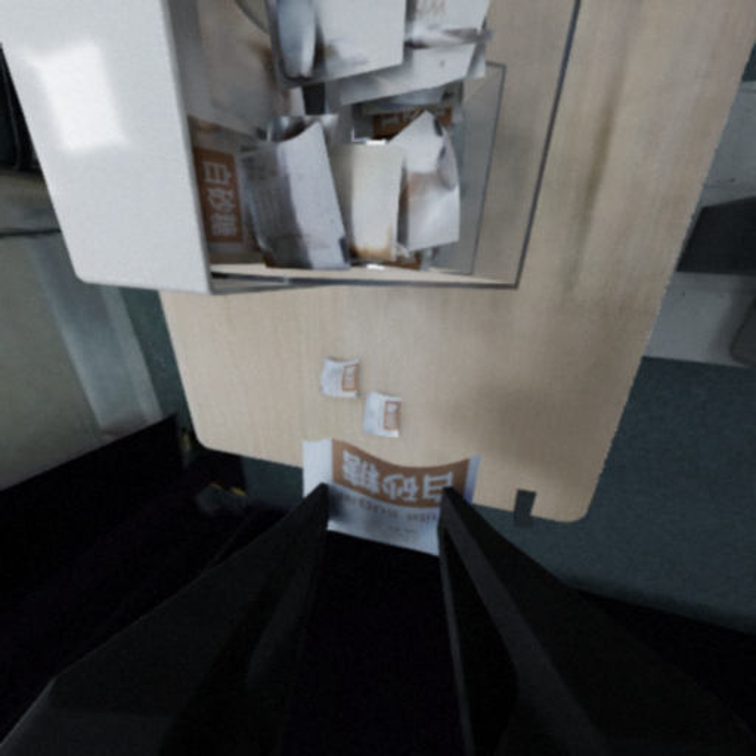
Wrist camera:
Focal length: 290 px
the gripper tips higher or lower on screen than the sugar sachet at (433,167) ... lower
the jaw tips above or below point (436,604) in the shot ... above
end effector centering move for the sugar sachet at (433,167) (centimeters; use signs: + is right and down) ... (2, -12)
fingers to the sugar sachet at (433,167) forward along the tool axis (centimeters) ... 7
